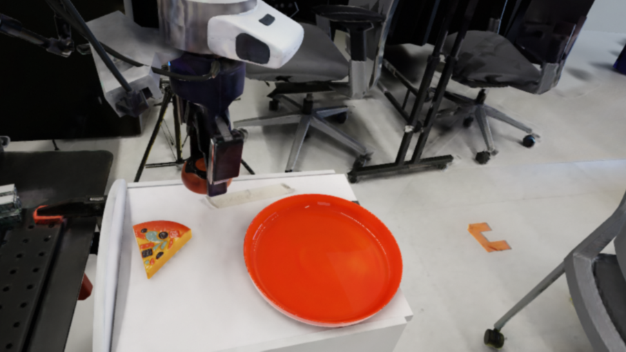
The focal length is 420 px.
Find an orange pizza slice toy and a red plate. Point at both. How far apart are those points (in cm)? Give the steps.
Orange pizza slice toy: pixel (153, 241), depth ≈ 46.0 cm
Red plate: pixel (319, 268), depth ≈ 47.7 cm
Offset in the image plane ≈ 18.6 cm
Depth offset = 47.7 − 46.0 = 1.7 cm
Straight-line distance = √(offset in the image plane² + depth offset²) = √(18.6² + 1.7²) = 18.7 cm
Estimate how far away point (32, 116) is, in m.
1.758
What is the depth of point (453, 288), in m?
1.515
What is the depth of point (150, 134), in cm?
197.6
